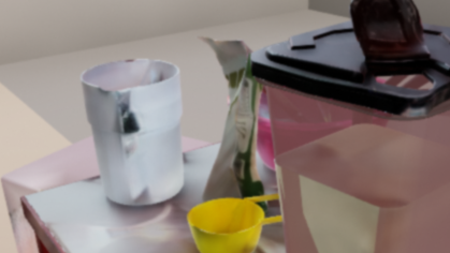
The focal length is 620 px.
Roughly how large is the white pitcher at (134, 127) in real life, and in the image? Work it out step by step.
Real span ≈ 19.6 cm
Opposite edges: (128, 60), (141, 204)
Span in the image = √((141 − 128)² + (204 − 60)²) = 145 px
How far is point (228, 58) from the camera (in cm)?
78.6
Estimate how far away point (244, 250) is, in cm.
67.4
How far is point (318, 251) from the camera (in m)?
0.52
